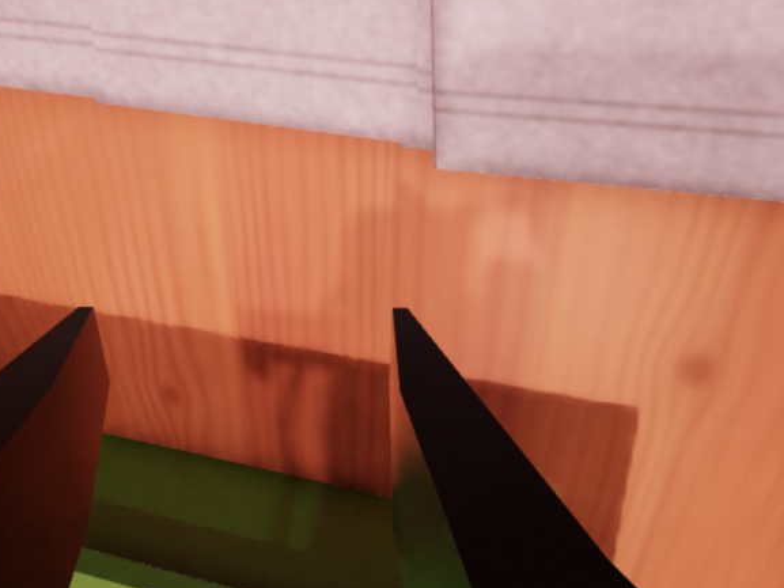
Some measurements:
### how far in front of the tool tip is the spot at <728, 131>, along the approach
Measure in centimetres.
About 8.6 cm

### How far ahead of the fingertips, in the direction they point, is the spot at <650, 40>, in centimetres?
About 9.2 cm

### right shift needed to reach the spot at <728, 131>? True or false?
True

